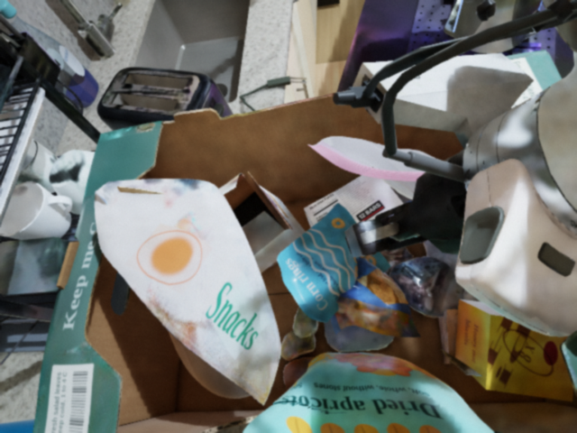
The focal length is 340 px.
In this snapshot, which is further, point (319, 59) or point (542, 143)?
point (319, 59)

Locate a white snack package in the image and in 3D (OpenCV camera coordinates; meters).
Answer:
(187,267), at (-0.106, 0.054, 0.358)

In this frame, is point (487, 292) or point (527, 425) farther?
point (527, 425)

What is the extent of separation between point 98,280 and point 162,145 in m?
0.22

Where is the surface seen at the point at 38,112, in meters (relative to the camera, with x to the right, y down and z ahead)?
(-0.408, -0.170, 0.554)

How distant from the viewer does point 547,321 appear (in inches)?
6.62

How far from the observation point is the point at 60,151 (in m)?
0.93

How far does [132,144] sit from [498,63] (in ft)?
1.43

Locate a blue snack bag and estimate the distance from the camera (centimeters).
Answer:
(319,260), 50.4 centimeters

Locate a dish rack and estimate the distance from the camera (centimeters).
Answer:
(89, 131), 68.9 centimeters

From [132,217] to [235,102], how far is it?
1.907 feet

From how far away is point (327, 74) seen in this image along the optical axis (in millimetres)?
2002

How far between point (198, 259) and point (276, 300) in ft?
1.03

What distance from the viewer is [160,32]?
1.21 meters

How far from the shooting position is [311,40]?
68.33 inches

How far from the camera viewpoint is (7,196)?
0.49m

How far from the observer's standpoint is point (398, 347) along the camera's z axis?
564 mm

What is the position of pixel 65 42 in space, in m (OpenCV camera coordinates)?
(-0.639, -0.497, 0.974)

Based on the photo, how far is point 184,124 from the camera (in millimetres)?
481
